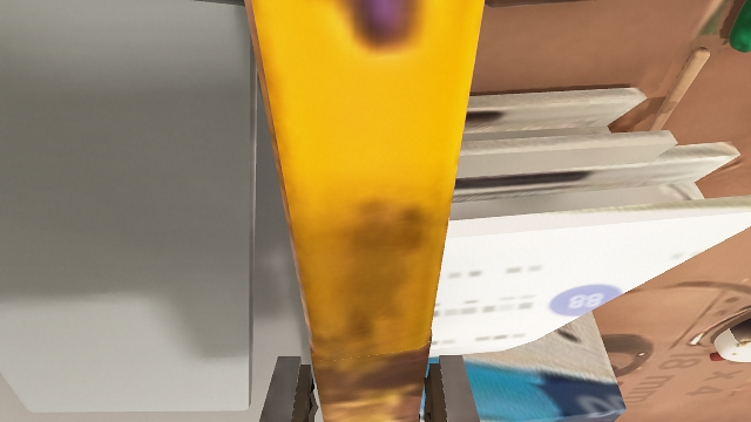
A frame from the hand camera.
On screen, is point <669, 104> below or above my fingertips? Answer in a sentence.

In the photo, point <669, 104> is above the fingertips.

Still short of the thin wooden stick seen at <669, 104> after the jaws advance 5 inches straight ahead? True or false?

True.

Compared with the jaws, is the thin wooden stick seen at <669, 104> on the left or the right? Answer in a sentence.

With respect to the fingers, the thin wooden stick seen at <669, 104> is located on the right.

